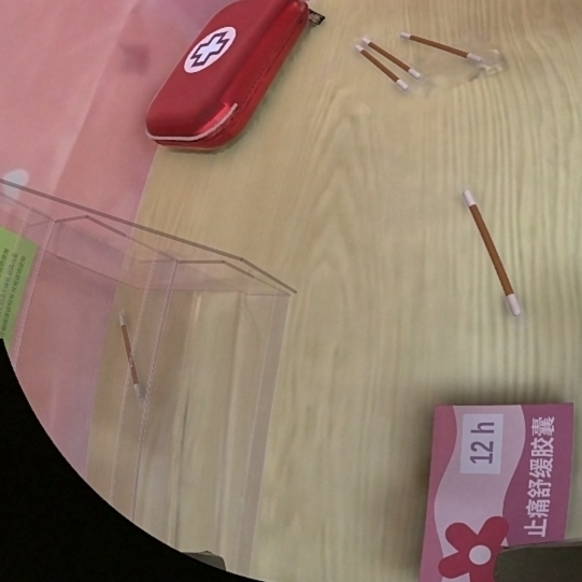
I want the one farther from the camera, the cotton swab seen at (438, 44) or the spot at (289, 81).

The spot at (289, 81)

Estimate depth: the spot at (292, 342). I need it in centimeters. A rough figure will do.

26 centimeters

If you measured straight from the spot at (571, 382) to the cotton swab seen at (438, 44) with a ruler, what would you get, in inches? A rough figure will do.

10 inches

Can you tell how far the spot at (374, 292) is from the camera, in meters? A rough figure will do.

0.24 meters

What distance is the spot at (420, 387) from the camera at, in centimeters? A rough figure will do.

21 centimeters

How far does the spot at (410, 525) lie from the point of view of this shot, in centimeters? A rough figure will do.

19 centimeters

